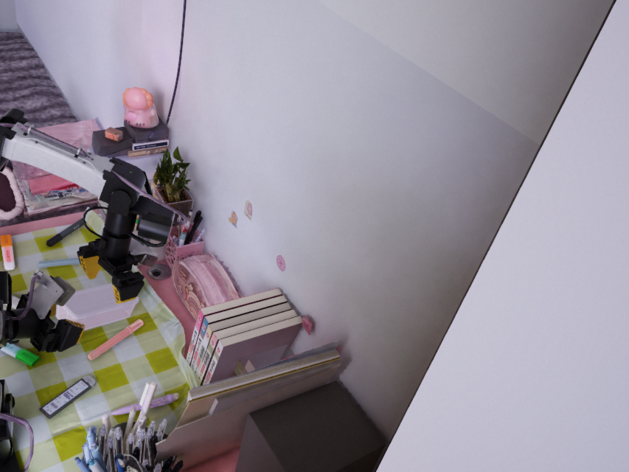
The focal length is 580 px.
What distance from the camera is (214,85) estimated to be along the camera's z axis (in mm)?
1185

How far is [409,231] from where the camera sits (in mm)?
811

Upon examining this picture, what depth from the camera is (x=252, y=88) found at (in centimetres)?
106.9

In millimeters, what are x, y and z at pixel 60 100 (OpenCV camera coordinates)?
(-948, -504, 2158)

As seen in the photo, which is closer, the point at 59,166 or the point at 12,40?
the point at 59,166

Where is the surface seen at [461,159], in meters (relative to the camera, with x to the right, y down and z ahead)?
(0.178, -0.092, 0.710)

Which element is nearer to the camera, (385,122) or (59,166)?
(385,122)

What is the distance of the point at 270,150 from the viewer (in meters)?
1.065

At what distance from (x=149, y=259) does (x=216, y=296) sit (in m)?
0.163

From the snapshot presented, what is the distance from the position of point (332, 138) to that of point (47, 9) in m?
1.721

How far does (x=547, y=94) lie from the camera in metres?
0.601

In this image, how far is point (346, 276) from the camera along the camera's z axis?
0.957 m

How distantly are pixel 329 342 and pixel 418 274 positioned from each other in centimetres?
29.0

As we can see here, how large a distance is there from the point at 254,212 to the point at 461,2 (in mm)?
619

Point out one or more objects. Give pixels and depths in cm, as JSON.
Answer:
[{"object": "pink highlighter", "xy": [124, 334], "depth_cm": 123.5}, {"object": "book", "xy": [237, 347], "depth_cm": 102.8}, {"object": "folder", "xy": [247, 391], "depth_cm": 86.2}, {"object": "flat upright panel", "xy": [198, 434], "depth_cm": 91.2}]

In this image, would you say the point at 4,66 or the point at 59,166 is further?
the point at 4,66

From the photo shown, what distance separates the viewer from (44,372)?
3.729 feet

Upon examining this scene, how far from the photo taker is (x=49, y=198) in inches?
64.38
